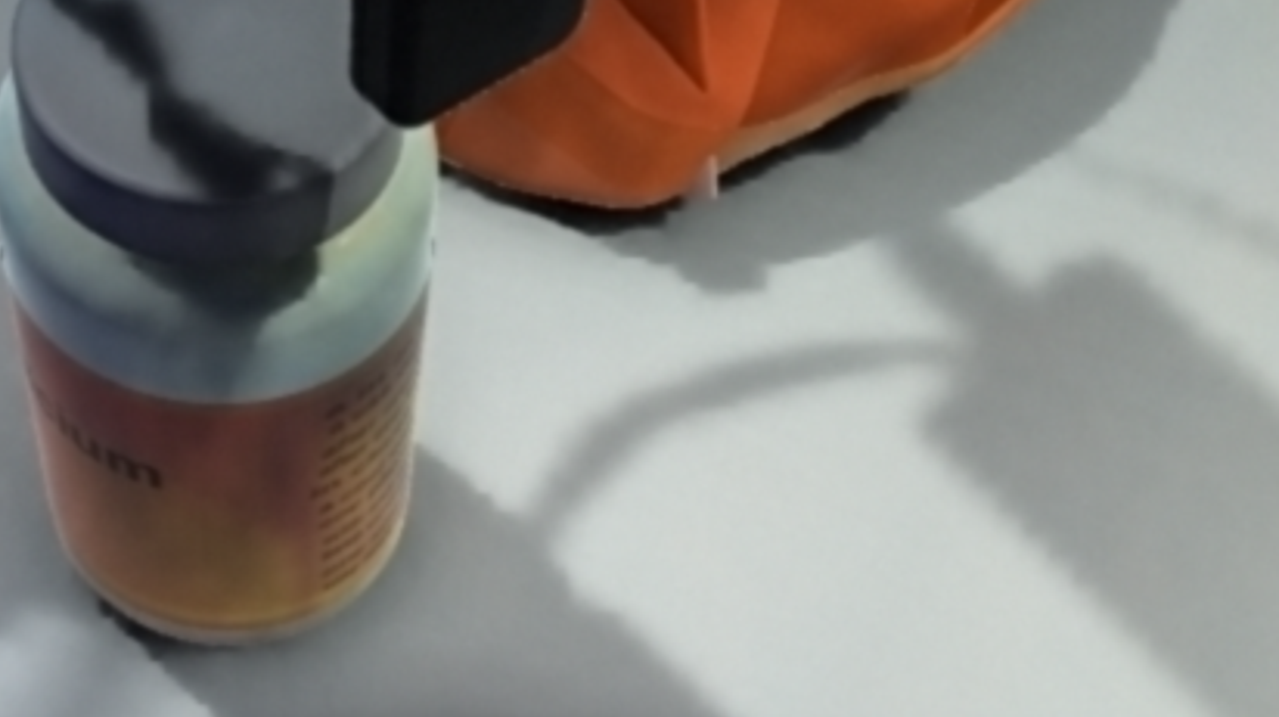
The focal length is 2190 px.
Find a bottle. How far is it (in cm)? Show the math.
Pixel: (240, 445)
Opposite edges: (19, 347), (418, 387)
Apparent span = √((418 − 19)² + (387 − 347)²) = 401 px
Actual span ≈ 4.8 cm
Depth = focal length × actual span ÷ apparent span = 2190 × 4.8 ÷ 401 = 26.2 cm
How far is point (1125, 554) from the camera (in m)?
0.334
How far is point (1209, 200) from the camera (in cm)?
36.6
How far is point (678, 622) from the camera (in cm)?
31.9
